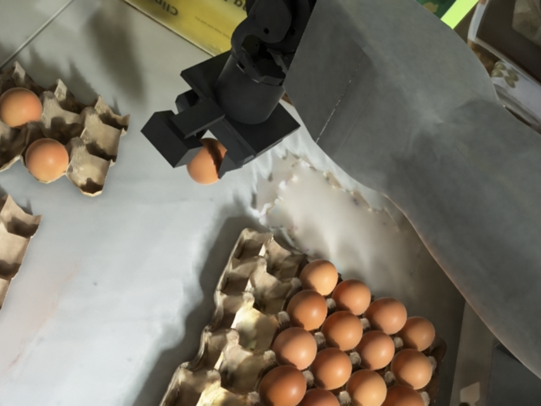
Input: Is point (260, 238) located more distant from the camera compared to the brown egg seen at (42, 155)? Answer yes or no.
Output: yes
Input: Which is further off, point (528, 300) or point (212, 180)?
Output: point (212, 180)
Input: What's the distance from my viewpoint to point (538, 235)?
Output: 30.4 cm
